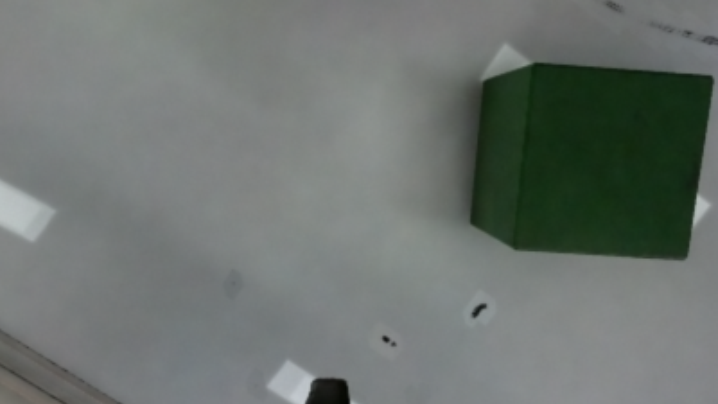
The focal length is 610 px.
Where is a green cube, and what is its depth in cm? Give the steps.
Position in the image: (629, 133)
Edge pixels: (475, 152), (699, 168)
Size in the image = √((699 − 475)² + (168 − 152)²) = 225 px
Real size ≈ 6.5 cm
Depth = focal length × real size ÷ size in the image = 610 × 6.5 ÷ 225 = 17.6 cm
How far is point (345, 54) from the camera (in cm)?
20.7
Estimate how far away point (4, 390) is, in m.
0.243
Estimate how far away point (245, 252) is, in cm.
21.8
